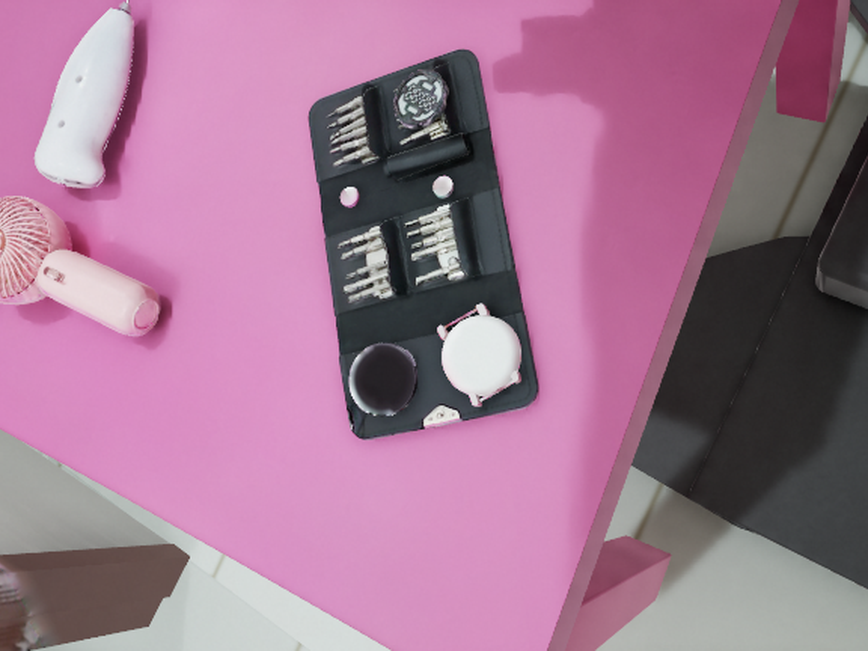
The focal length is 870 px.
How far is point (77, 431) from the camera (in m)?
0.541
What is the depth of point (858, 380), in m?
0.755
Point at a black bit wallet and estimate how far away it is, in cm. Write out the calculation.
Pixel: (434, 270)
Edges: (383, 75), (447, 424)
Size in pixels = sqrt((447 - 383)^2 + (424 - 75)^2) = 355 px
Physical size: about 20.7 cm
Depth = focal length * physical size / size in pixels = 870 * 20.7 / 355 = 50.7 cm
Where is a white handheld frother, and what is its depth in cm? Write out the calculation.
Pixel: (103, 98)
Edges: (64, 186), (109, 9)
Size in pixels = sqrt((109 - 64)^2 + (186 - 9)^2) = 183 px
Physical size: about 12.0 cm
Depth = focal length * physical size / size in pixels = 870 * 12.0 / 183 = 57.0 cm
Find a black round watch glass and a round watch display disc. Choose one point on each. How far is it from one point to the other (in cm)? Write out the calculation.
Black round watch glass: pixel (371, 377), depth: about 46.7 cm
Round watch display disc: pixel (424, 104), depth: about 48.0 cm
Difference in the image plane: about 15.3 cm
Depth difference = 48.0 - 46.7 = 1.3 cm
Total distance = sqrt(difference in the image plane^2 + depth difference^2) = sqrt(15.3^2 + 1.3^2) = 15.4 cm
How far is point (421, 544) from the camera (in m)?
0.448
